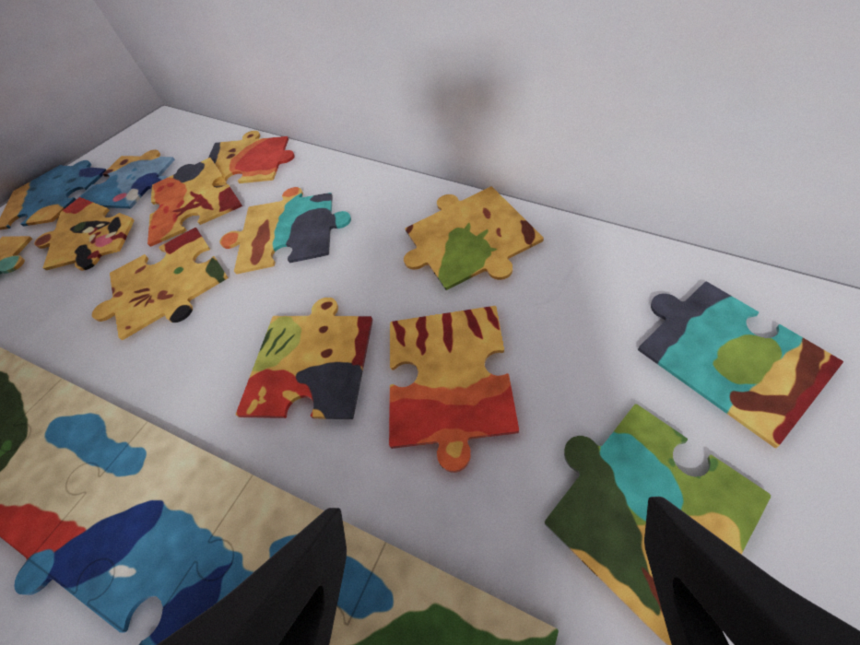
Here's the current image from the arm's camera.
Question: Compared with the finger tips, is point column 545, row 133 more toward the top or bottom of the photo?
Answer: Point column 545, row 133 is closer to the top edge than the finger tips.

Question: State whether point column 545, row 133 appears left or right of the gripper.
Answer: Right.

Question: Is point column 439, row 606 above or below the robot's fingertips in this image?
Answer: In the image, point column 439, row 606 is below the robot's fingertips.

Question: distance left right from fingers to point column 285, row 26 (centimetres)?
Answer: About 11.7 cm to the left.

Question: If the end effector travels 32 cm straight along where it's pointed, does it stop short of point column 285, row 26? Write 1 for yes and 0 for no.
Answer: 0

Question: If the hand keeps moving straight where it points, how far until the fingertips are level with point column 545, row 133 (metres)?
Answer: Looks like 0.158 m.

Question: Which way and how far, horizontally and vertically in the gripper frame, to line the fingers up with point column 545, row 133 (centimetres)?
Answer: Go 3.0 cm to the right and 8.7 cm up.

